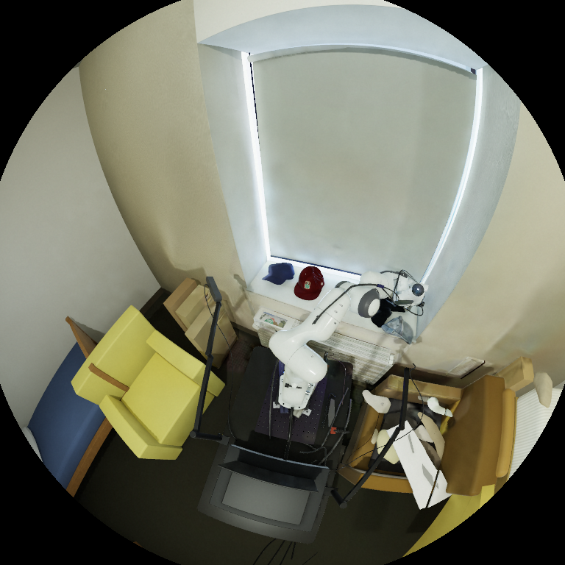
[request] Can you tell how far the red cap located at (313, 274) is from the camera? In mm, please.
[reply] 1456
[request] Which one is more in the foreground, the laptop located at (257, 489) or the carton located at (193, 305)?
[reply] laptop
[request] Measure the surface at (461, 371) to the laptop located at (257, 489), straight line. In mm, please.
[reply] 1551
[request] Which of the surface at (360, 184) or the surface at (240, 455) is the shorter distance from the camera?
[reply] surface at (240, 455)
[request] How far from the camera would you say the window roller blind located at (365, 125) is? In mm, please.
[reply] 773
